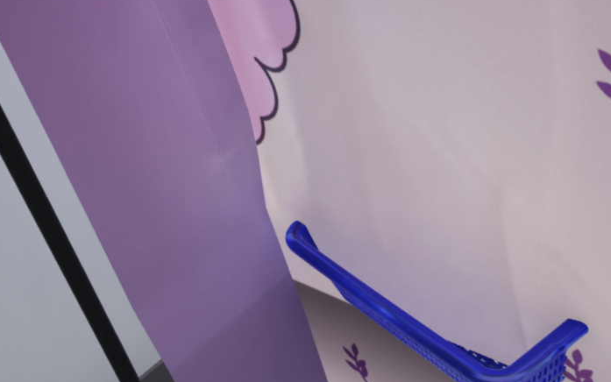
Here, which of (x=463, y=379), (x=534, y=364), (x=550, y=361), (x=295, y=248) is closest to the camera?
(x=534, y=364)

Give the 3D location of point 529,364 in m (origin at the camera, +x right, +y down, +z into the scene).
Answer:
(0.188, 0.145, 0.746)

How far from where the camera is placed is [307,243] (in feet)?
3.173

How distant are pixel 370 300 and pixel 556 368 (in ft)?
0.604

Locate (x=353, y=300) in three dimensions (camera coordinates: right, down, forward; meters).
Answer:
(0.053, 0.121, 0.990)

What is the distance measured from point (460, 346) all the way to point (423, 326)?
0.124 metres

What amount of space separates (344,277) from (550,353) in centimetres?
23.1

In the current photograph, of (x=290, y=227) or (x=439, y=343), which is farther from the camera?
(x=290, y=227)

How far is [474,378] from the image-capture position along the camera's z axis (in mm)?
752

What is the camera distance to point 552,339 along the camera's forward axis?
0.760m

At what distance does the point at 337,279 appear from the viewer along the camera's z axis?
903mm

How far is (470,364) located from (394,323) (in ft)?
0.312

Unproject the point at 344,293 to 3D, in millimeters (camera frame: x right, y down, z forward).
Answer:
(44, 115, 1000)

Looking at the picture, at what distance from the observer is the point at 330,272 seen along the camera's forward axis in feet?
2.998

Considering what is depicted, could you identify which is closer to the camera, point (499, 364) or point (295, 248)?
point (499, 364)

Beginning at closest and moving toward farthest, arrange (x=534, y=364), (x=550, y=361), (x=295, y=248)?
(x=534, y=364) → (x=550, y=361) → (x=295, y=248)

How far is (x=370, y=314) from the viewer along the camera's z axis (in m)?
0.974

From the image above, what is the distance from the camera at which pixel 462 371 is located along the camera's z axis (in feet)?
2.504

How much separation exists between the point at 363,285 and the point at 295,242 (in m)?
0.115

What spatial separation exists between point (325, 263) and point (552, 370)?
25.2cm

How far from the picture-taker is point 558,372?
0.827m

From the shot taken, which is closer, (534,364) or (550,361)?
(534,364)

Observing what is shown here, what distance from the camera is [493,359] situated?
897 mm
